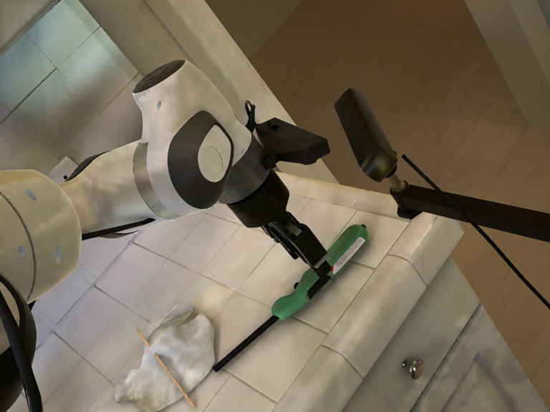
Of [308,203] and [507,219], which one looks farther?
[308,203]

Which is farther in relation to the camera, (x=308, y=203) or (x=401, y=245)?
(x=308, y=203)

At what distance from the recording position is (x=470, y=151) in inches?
96.35

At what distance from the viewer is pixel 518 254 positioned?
2024mm

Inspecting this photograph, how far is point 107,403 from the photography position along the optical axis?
3.481 ft

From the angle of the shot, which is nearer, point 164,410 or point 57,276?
point 57,276

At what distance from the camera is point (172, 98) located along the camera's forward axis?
29.10 inches

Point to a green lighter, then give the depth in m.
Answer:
[282,308], 0.962 m

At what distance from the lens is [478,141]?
8.074 feet

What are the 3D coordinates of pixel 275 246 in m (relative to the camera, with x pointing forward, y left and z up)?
(1.101, -0.001, -0.065)

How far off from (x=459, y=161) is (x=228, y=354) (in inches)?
66.25

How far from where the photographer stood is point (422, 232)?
940 mm

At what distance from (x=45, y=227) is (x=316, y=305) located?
510 millimetres

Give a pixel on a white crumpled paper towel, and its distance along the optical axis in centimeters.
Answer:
(188, 364), 99.3 centimeters

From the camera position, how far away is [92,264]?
132.2 centimetres

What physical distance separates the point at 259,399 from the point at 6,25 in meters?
0.573

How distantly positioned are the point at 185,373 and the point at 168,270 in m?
0.273

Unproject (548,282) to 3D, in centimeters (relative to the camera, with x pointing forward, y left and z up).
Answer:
(190.3, -75.7, -21.1)

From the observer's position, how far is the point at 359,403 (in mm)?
939
